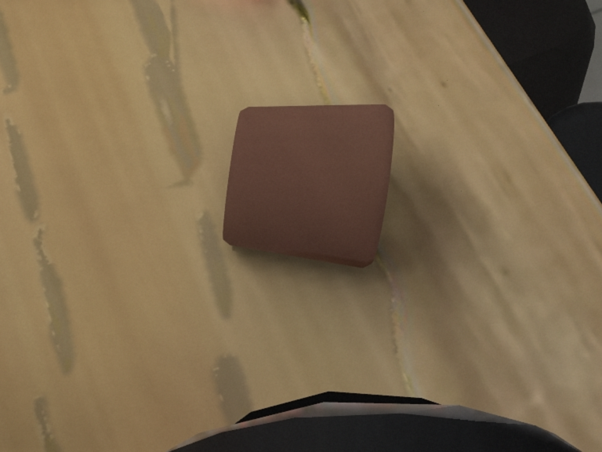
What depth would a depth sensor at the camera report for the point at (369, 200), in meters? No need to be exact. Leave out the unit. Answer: 0.43
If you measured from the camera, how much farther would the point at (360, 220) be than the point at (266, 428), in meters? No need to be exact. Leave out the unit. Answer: 0.31
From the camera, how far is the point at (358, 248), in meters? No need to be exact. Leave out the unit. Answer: 0.44
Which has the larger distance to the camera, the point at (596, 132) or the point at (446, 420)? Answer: point at (596, 132)
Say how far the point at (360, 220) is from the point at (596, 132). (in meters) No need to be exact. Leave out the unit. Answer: 0.63
